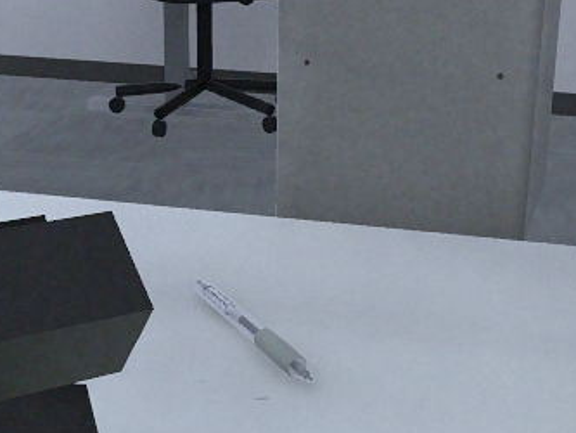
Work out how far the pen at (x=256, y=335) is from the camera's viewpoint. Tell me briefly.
The pen at (x=256, y=335) appears at a camera distance of 0.619 m.
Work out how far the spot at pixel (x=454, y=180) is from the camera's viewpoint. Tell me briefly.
The spot at pixel (x=454, y=180) appears at a camera distance of 0.846 m.
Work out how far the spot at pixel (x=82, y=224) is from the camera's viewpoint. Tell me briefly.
The spot at pixel (x=82, y=224) appears at a camera distance of 0.221 m.
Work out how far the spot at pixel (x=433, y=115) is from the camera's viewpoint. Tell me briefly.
The spot at pixel (x=433, y=115) appears at a camera distance of 0.836 m.
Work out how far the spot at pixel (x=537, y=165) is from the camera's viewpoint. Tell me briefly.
The spot at pixel (x=537, y=165) appears at a camera distance of 0.887 m.
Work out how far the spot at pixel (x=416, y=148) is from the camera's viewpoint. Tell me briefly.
The spot at pixel (x=416, y=148) appears at a camera distance of 0.847 m.
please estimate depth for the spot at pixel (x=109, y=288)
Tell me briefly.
Measured from the camera, the spot at pixel (x=109, y=288) is 0.215 m away.
